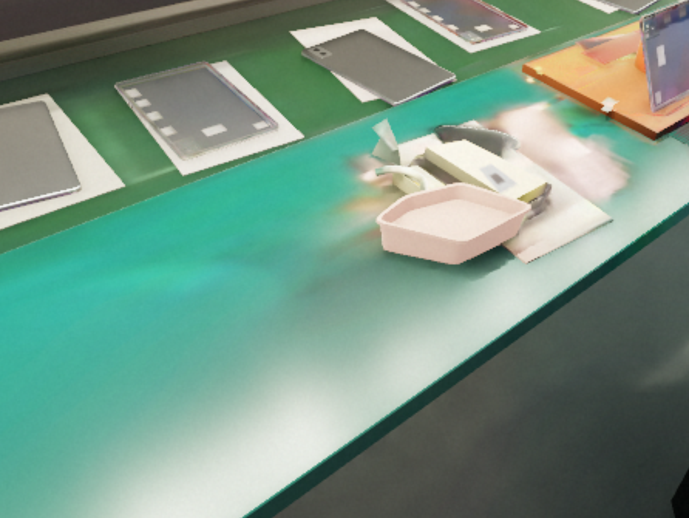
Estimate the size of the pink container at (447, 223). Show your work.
Physical span ≈ 20.2 cm
Edges: (381, 241), (531, 205)
Span in the image = √((531 - 381)² + (241 - 205)²) = 154 px
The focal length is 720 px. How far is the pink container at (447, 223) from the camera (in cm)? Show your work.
Distance = focal length × physical span / span in the image = 720 × 20.2 / 154 = 94.4 cm
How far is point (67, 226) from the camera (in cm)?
93.0
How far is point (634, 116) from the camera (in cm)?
123.3
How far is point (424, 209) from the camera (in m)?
0.948
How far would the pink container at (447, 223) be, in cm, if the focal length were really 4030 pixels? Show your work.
Distance = focal length × physical span / span in the image = 4030 × 20.2 / 154 = 528.6 cm
